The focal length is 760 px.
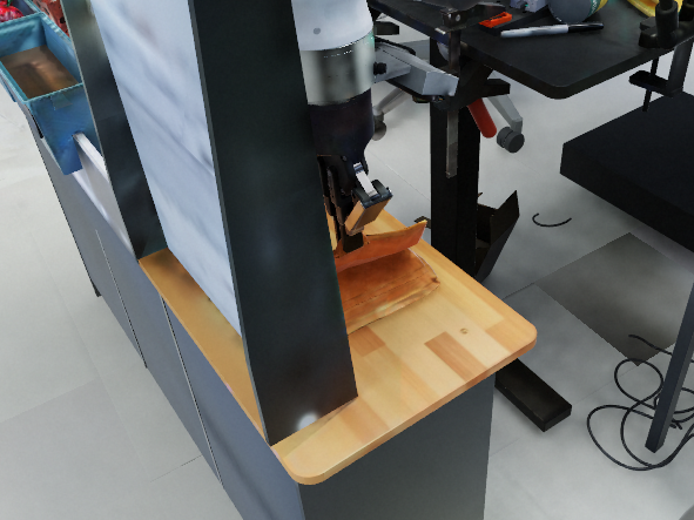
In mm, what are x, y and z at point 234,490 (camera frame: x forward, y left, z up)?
(1169, 174, -355)

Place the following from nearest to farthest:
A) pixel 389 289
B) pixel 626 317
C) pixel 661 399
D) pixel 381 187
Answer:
pixel 381 187 < pixel 389 289 < pixel 661 399 < pixel 626 317

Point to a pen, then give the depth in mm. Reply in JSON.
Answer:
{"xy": [581, 28], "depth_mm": 977}

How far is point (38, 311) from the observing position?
5.678 ft

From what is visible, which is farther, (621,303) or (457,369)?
(621,303)

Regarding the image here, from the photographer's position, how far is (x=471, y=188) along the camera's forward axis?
1.312 metres

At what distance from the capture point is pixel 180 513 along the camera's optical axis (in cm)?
131.0

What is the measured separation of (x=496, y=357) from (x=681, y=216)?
1.029 meters

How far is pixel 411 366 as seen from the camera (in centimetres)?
76.3

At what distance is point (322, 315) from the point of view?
0.645 meters

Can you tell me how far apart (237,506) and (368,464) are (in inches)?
19.11

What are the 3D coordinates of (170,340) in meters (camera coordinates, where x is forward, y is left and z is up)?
(1.078, 0.250, -0.115)

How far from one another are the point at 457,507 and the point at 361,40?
2.114ft

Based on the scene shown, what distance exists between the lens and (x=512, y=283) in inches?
66.26

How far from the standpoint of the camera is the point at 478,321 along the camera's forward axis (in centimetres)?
80.4

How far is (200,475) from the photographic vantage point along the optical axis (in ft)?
4.475

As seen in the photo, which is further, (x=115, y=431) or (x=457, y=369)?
(x=115, y=431)

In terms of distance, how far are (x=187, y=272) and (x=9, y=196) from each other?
1.420 metres
